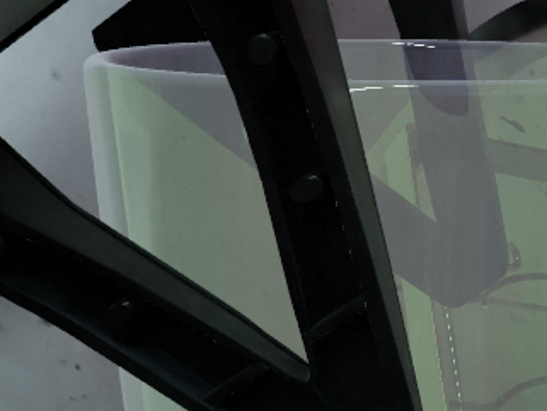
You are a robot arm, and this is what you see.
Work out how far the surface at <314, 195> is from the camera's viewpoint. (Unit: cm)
14.2
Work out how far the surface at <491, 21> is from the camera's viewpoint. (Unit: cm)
36.5
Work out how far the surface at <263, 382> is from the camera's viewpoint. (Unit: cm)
15.3
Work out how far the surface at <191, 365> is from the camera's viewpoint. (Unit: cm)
15.5
